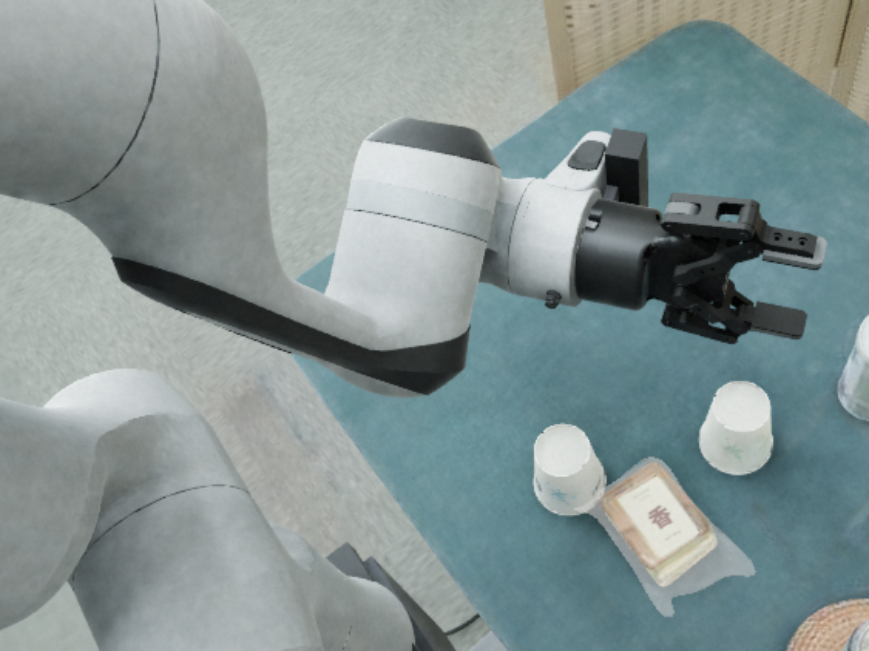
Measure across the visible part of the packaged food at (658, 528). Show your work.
True span: about 12.6 cm
Edge pixels: (617, 479), (706, 587)
Span in the image = sqrt((706 - 617)^2 + (587 - 479)^2) = 140 px
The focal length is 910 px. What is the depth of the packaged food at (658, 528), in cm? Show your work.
Depth = focal length * true span / span in the image = 910 * 12.6 / 140 = 81.9 cm
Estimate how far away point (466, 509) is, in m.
0.91
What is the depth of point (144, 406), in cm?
53.4
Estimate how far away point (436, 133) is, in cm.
57.2
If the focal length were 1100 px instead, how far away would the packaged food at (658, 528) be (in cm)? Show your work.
Depth = focal length * true span / span in the image = 1100 * 12.6 / 140 = 99.0 cm
